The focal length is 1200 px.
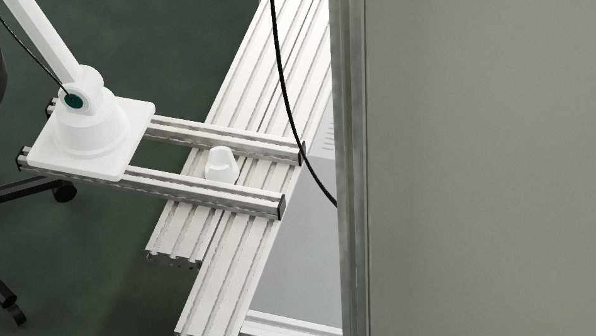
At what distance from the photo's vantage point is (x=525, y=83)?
1105 mm

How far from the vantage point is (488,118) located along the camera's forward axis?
115.0 cm

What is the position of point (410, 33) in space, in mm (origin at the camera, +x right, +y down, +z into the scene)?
(102, -123, 1100)

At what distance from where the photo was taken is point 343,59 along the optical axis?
111.5 centimetres

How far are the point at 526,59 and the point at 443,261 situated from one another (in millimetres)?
321

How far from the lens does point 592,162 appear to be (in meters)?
1.154

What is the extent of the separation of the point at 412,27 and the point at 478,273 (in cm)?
35.2

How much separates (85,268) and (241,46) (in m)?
0.901

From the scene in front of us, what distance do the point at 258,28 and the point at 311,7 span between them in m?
0.103

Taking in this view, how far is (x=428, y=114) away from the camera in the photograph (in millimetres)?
1170

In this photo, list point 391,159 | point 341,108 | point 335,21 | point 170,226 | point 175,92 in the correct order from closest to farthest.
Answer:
point 335,21, point 341,108, point 391,159, point 170,226, point 175,92

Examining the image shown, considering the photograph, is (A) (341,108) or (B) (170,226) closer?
(A) (341,108)

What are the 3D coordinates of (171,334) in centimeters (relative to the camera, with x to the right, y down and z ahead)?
(-27.6, 36.2, 262.9)

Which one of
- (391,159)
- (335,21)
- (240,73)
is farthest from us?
(240,73)

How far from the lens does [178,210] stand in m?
1.839

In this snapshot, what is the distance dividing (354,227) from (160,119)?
71.0cm

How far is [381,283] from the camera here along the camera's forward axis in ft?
4.568

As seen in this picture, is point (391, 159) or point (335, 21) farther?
point (391, 159)

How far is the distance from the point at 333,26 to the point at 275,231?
0.760 meters

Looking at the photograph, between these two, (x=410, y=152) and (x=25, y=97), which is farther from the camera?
(x=25, y=97)

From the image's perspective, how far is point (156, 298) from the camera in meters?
2.697

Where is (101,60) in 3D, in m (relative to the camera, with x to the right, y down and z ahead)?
(-0.528, -0.288, 3.241)

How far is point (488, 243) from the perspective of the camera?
1286 mm
